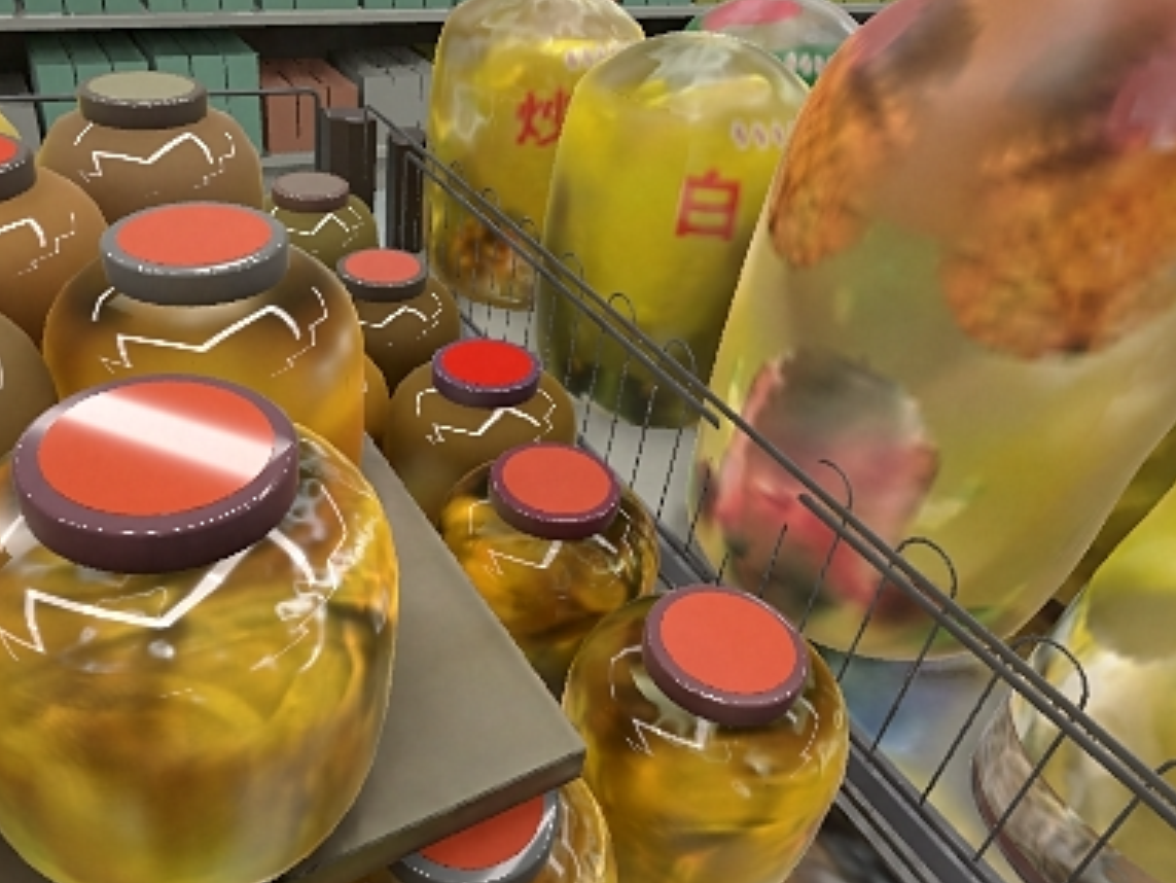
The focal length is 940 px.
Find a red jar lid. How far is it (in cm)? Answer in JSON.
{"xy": [174, 492], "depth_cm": 23.5}
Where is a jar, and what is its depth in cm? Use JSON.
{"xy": [121, 723], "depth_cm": 22.0}
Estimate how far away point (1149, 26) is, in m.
0.413
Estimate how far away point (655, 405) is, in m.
0.784
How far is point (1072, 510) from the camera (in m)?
0.513
